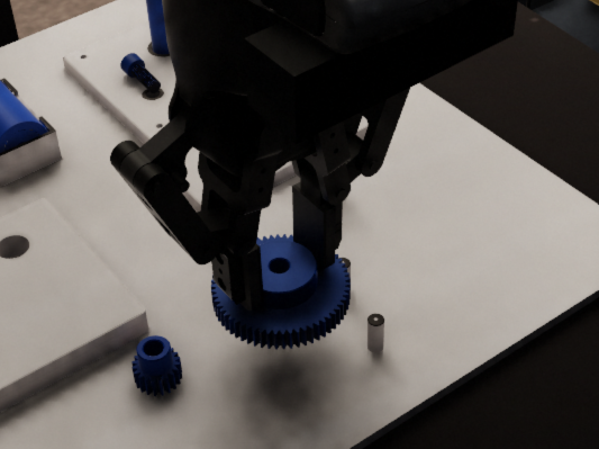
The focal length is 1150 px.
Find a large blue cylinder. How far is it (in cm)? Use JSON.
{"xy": [5, 116], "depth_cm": 63.2}
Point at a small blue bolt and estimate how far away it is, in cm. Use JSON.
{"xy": [141, 73], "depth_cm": 68.1}
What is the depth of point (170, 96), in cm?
67.7
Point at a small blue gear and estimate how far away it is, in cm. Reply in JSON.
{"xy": [164, 366], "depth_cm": 51.6}
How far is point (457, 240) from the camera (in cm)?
58.5
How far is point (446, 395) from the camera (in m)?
0.520
